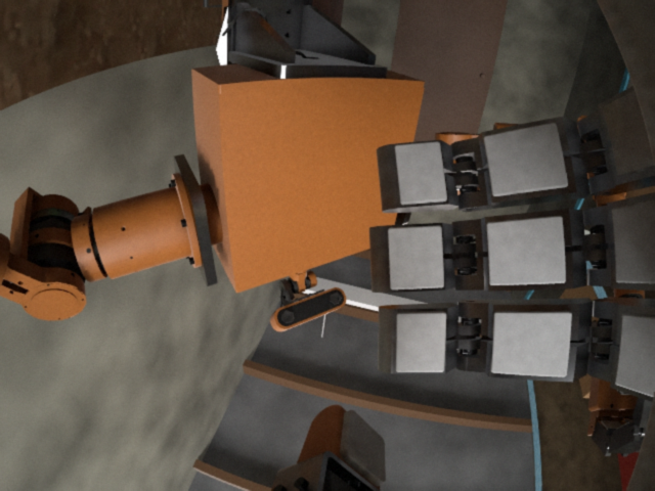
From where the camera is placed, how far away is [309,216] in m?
0.462

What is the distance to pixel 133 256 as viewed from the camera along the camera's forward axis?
0.372m

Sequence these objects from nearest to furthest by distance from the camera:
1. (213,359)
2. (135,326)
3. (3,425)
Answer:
1. (3,425)
2. (135,326)
3. (213,359)

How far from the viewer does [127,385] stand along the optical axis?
809 mm

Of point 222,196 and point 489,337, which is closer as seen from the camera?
point 489,337

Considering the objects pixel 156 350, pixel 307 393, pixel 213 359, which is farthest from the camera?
pixel 307 393

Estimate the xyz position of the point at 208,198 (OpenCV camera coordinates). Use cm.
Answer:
(-15.9, -6.2, 42.0)

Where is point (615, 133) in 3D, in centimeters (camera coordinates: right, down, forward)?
(10.0, -3.9, 7.9)

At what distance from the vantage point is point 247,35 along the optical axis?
1.322 feet

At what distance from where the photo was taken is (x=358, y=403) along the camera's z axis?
1809 mm

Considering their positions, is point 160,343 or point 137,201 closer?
point 137,201

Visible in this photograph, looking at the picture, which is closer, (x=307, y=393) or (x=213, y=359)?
(x=213, y=359)

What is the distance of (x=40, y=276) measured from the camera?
28.3 cm

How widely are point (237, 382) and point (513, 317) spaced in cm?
200.8

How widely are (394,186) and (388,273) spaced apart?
0.122ft

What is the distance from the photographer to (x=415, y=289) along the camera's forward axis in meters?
0.136

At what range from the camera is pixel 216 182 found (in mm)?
395

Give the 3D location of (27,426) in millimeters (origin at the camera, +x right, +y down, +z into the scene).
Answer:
(-652, 392, 428)

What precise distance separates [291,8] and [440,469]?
6.897 feet

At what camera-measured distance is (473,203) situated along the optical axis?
13.5 centimetres

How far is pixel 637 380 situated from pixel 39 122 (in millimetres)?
749

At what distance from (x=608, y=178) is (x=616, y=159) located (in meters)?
0.014

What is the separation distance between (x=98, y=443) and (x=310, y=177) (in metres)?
0.947
